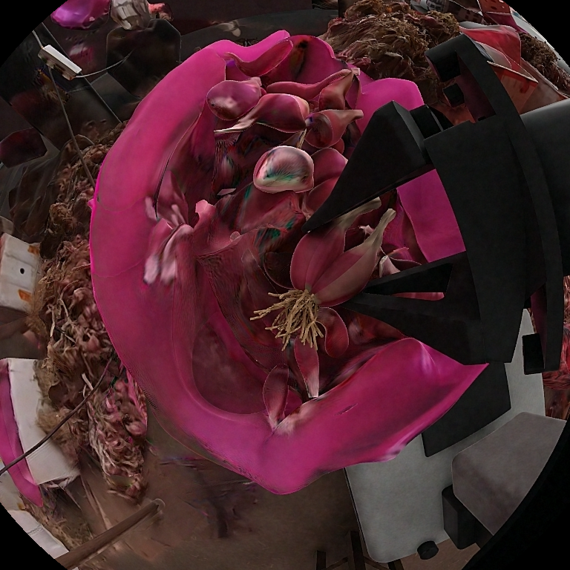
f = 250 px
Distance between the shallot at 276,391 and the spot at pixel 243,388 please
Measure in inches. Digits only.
1.7
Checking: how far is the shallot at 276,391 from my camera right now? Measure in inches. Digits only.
6.6
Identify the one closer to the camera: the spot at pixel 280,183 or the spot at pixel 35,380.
spot at pixel 280,183
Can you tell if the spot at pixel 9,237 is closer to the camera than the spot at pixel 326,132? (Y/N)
N
